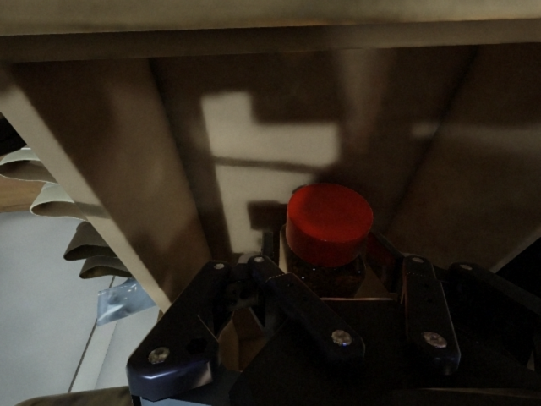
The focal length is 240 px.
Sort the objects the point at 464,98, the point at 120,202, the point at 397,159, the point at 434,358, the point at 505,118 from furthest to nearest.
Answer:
the point at 397,159 > the point at 464,98 > the point at 505,118 > the point at 120,202 > the point at 434,358

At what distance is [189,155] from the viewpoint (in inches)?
6.02

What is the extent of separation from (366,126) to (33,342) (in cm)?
100.2

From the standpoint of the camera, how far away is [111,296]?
558mm

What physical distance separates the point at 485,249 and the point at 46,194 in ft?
1.937

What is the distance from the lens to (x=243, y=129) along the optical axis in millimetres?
145

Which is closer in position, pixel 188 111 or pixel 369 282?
pixel 188 111

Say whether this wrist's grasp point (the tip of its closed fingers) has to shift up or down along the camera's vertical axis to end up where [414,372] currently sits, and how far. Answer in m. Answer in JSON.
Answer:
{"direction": "down", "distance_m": 0.017}

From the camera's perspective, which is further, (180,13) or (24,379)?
(24,379)

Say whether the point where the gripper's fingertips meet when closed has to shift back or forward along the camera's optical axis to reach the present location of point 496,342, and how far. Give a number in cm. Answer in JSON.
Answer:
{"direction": "back", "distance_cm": 7.4}

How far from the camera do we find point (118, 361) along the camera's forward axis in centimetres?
65.5

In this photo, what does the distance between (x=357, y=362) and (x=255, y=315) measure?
0.195 ft

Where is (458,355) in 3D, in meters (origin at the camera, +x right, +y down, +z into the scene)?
(0.048, 0.039, 0.062)

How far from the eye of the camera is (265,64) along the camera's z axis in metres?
0.121

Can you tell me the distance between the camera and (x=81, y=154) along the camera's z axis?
0.212ft

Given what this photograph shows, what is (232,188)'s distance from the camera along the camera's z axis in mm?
175

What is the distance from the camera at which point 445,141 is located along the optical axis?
0.497 ft

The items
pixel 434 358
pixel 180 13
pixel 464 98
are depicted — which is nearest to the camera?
pixel 180 13

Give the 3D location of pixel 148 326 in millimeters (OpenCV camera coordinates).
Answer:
(-364, 366, 719)

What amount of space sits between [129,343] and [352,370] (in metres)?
0.833

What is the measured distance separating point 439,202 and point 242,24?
178mm

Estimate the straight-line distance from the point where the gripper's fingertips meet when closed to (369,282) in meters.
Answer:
0.146

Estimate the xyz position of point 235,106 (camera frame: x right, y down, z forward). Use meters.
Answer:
(-0.020, -0.054, 0.134)

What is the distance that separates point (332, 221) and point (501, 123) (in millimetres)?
95

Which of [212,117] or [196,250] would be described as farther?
[196,250]

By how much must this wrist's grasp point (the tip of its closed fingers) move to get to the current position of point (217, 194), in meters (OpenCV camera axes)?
(-0.072, -0.033, 0.010)

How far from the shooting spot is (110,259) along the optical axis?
0.543m
